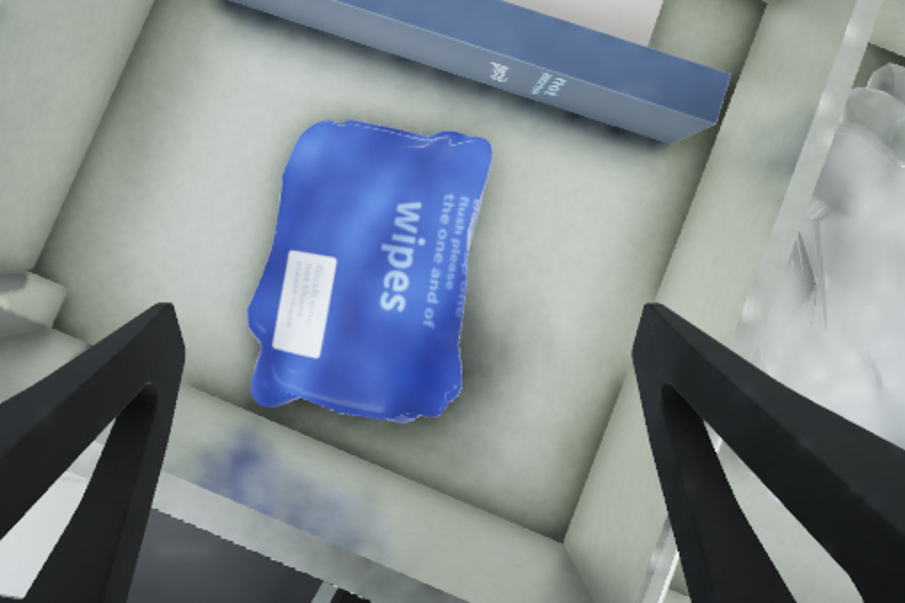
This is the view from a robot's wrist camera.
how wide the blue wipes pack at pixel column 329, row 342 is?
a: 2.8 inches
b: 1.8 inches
a
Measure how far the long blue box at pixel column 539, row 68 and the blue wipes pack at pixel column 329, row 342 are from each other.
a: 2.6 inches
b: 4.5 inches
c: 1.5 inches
b
